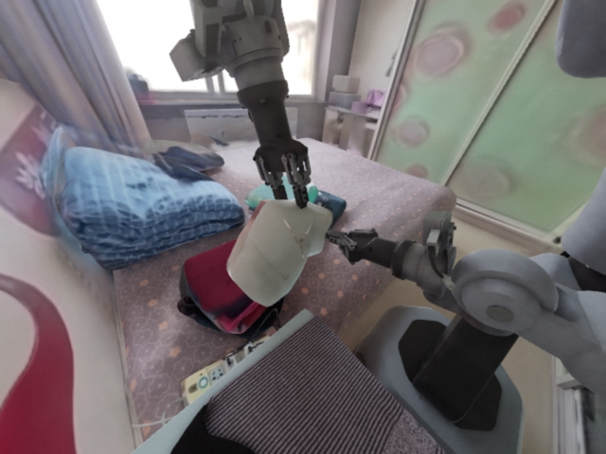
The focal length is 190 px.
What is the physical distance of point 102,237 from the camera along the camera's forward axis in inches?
22.67

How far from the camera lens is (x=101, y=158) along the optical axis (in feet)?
2.605

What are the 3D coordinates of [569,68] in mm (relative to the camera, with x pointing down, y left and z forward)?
(-215, -362, 257)

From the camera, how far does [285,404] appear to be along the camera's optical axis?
0.964 ft

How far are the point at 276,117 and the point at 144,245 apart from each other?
71.2 cm

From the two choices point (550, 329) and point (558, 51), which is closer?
point (550, 329)

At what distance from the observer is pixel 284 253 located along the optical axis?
322 mm

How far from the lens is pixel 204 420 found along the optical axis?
0.273 meters

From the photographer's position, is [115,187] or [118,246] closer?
[118,246]

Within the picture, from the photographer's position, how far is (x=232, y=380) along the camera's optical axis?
309mm

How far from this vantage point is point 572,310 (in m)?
0.211

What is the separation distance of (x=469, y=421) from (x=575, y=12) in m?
0.949

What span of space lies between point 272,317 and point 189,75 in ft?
1.867

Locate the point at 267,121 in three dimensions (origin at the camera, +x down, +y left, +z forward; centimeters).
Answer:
(-13.9, 4.7, 24.9)

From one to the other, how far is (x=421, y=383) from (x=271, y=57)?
2.996ft

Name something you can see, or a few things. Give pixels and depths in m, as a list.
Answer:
- blue quilt (131, 227): 0.620 m
- folded cream garment (257, 251): 0.299 m

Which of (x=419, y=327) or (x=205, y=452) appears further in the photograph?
(x=419, y=327)

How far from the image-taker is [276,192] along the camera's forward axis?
0.333 m
